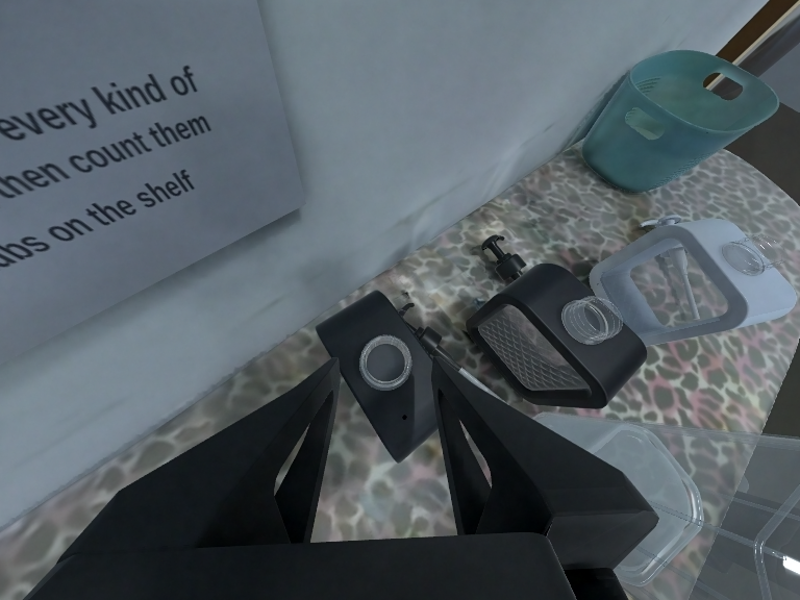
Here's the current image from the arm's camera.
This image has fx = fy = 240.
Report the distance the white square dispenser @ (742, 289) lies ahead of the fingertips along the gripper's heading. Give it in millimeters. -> That'd be 64 mm.
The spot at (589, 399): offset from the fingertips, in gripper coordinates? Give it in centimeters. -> Measured from the fingertips in gripper coordinates, the spot at (589, 399) lies 13.6 cm right, 5.1 cm down and 1.9 cm forward.
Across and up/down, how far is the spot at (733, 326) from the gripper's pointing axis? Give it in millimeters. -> In the tool frame, pointing the fingers straight at the spot at (733, 326) calls for a shift of 271 mm right and 19 mm down.
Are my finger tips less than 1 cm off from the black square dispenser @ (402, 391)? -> No.
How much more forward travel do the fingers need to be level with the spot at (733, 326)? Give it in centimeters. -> The spot at (733, 326): 5.6 cm.
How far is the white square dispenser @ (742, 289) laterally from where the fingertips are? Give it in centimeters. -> Something like 27.1 cm right.
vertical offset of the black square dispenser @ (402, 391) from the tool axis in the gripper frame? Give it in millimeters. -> For the arm to point straight at the black square dispenser @ (402, 391), its up/down shift in gripper coordinates is 26 mm down.
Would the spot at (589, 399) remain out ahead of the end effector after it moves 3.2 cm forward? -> No.
